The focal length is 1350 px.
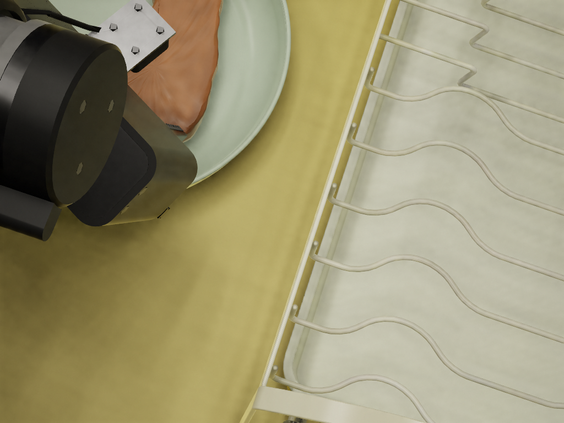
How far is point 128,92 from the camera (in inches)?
25.40

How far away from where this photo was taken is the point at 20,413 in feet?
2.317

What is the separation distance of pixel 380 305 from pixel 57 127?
0.359 m

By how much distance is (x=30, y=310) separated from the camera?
725 mm

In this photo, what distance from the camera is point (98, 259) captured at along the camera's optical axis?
73.8cm

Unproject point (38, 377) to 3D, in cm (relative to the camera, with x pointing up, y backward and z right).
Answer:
(-8.8, -71.4, -12.9)

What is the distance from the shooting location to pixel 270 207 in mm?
761

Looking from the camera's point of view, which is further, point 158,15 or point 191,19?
point 191,19

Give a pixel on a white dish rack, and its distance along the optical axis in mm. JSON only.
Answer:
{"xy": [315, 406], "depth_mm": 616}

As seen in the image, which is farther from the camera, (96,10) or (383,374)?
(96,10)

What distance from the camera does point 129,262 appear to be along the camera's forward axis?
2.428ft

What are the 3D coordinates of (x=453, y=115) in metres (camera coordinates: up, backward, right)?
(0.056, -0.784, 0.100)

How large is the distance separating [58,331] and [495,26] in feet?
1.032

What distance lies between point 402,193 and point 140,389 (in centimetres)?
18.4

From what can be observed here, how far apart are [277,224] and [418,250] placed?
0.081 m

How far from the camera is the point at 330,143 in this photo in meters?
0.778

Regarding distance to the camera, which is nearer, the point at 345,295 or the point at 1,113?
the point at 1,113

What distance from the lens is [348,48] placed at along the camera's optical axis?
2.623ft
